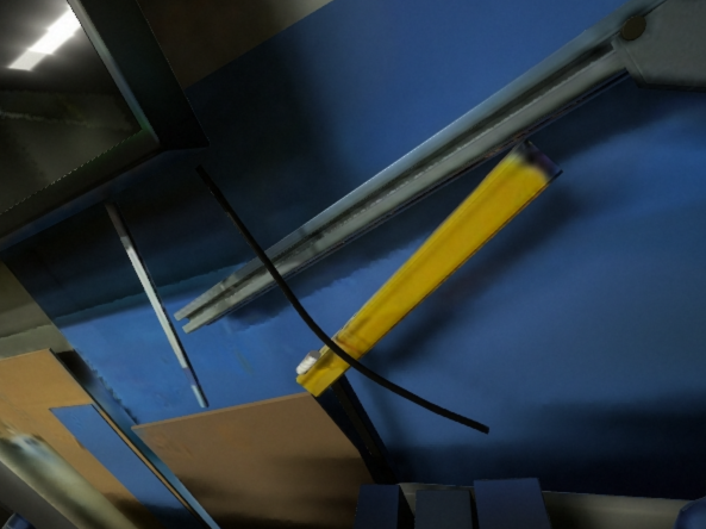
<question>distance from camera to pixel (460, 247)? Reply in plain English.</question>
<answer>It's roughly 10.3 inches from the lens.</answer>
<question>In terms of distance from the camera, does pixel (213, 428) exceed pixel (503, 200)? Write 1 for yes and 0 for no.</question>
<answer>1</answer>
<question>what depth is pixel (152, 119) at
Reply in plain English.</question>
<answer>That's 7.8 inches.</answer>
<question>Report the depth value at pixel (42, 55). Reply in plain English.</question>
<answer>It's roughly 7.6 inches from the lens.</answer>
